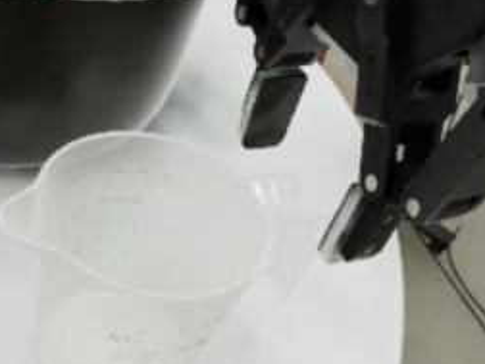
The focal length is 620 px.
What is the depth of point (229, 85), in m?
0.467
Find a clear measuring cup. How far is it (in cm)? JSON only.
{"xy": [99, 318], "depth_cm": 19.3}
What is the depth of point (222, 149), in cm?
40.2
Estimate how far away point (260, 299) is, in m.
0.315
